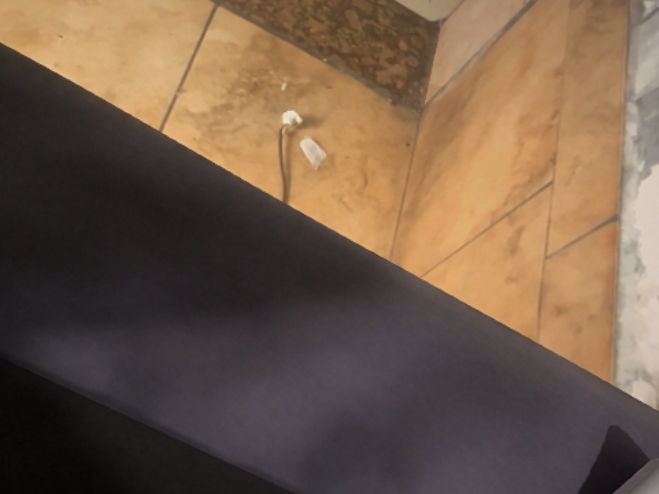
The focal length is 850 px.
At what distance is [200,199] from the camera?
174 mm

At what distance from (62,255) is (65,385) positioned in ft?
0.079

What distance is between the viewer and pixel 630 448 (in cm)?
19.5

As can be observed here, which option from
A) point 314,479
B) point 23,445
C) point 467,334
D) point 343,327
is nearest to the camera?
point 23,445

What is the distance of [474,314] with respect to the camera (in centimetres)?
21.4

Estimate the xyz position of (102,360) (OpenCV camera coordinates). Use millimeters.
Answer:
(-37, 19, 138)

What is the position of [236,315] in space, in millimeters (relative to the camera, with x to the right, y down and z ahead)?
(-17, 13, 157)

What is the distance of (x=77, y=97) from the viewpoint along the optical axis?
183 millimetres

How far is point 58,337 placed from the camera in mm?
136

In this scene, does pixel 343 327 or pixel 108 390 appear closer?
pixel 108 390

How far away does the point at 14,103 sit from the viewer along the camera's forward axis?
16.3 centimetres

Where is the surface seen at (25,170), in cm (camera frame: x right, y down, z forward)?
(-5.5, -1.4, 15.2)

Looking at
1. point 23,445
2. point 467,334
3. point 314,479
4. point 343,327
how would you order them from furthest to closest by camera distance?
point 467,334, point 343,327, point 314,479, point 23,445

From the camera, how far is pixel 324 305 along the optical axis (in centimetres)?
17.1

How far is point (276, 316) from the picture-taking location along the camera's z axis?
162 mm

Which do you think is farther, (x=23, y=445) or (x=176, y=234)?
(x=176, y=234)

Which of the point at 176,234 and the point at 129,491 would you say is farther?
the point at 176,234

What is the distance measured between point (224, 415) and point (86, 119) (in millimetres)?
71

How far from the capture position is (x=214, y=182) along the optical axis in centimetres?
18.5

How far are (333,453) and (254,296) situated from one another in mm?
33

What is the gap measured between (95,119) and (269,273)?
0.162 ft

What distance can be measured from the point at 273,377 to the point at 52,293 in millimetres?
41
